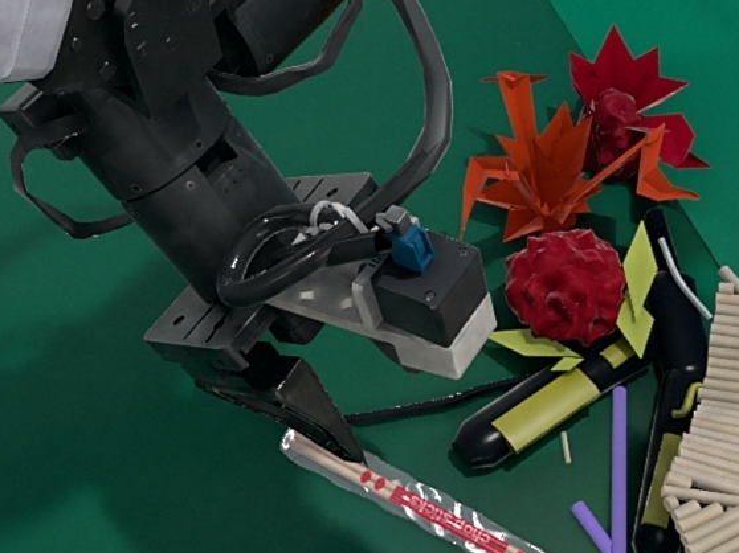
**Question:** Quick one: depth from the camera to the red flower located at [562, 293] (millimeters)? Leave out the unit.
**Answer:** 616

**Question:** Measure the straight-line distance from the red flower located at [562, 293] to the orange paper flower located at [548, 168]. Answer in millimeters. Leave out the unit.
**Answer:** 80

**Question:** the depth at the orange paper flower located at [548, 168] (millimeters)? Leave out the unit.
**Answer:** 658

